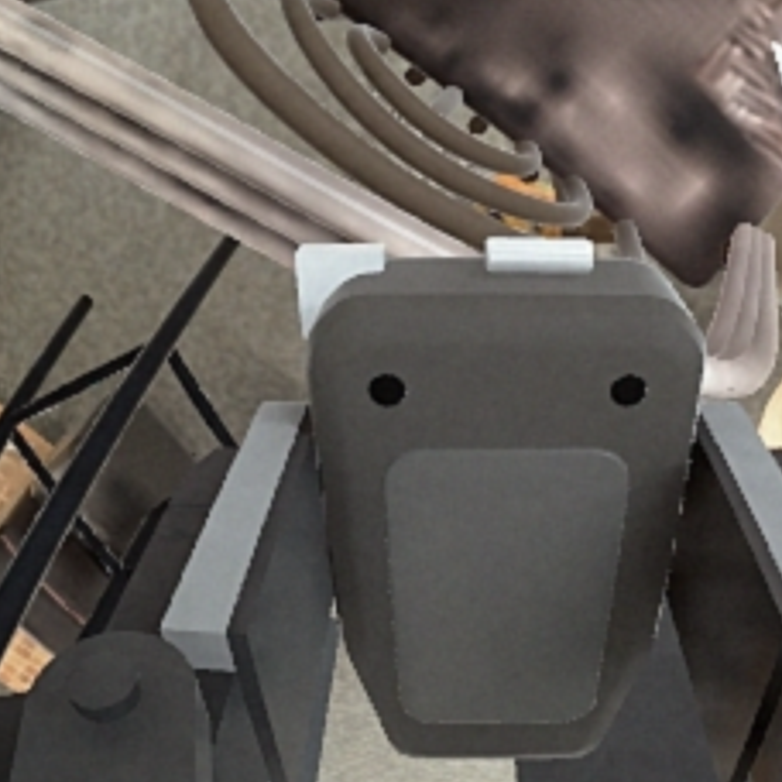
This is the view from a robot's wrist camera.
**Question:** Planning a pinch grasp on the dark grey gadget located at (437,409): how wide is it?
1. 6 cm
2. 4 cm
3. 2 cm
**Answer:** 2

**Question:** Work out how far the dark grey gadget located at (437,409) is from the camera's viewpoint.
1. 14 cm
2. 7 cm
**Answer:** 2

